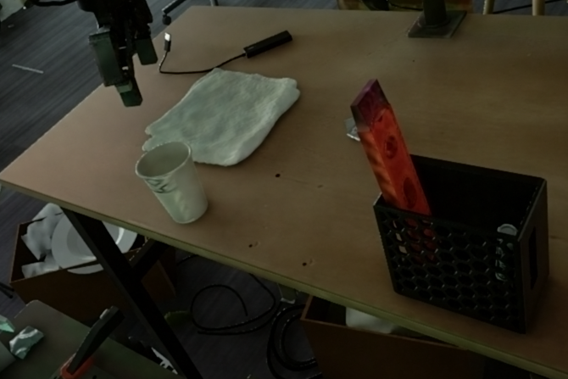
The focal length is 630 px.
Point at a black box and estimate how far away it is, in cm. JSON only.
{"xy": [467, 227], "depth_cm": 54.9}
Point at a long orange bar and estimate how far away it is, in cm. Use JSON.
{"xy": [390, 172], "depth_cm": 58.8}
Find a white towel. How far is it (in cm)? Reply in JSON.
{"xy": [222, 110], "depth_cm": 104.2}
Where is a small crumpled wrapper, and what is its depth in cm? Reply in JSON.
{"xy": [24, 338], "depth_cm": 87.7}
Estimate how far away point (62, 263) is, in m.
1.88
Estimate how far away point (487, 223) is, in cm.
63.0
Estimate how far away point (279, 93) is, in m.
1.02
